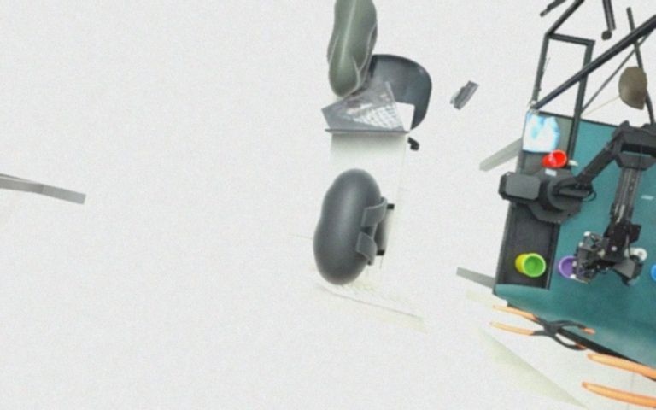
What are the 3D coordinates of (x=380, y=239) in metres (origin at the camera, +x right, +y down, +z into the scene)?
(0.207, 0.137, 1.508)

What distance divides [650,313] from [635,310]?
53 millimetres

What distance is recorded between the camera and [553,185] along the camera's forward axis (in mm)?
1338

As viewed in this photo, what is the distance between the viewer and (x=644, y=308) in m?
1.392

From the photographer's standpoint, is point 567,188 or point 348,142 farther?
point 348,142

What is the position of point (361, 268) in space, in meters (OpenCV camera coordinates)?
(0.111, 0.209, 1.254)

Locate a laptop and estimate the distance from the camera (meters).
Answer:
(349, 117), 1.532 meters

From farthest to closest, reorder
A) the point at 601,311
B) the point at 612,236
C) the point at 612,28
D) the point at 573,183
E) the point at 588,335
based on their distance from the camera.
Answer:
the point at 612,28
the point at 601,311
the point at 573,183
the point at 612,236
the point at 588,335

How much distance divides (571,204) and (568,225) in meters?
0.142

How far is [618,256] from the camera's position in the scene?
1.014 meters

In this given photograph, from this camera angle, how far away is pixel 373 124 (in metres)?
1.523

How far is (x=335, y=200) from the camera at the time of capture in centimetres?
115.7

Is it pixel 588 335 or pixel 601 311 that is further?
pixel 601 311

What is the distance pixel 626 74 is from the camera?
174.7 centimetres

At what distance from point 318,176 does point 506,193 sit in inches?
27.95

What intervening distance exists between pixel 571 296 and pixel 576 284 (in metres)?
0.047

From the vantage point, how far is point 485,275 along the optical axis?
1.681 meters

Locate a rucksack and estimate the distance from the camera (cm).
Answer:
(351, 192), 114.5 cm

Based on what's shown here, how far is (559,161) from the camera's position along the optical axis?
4.688ft
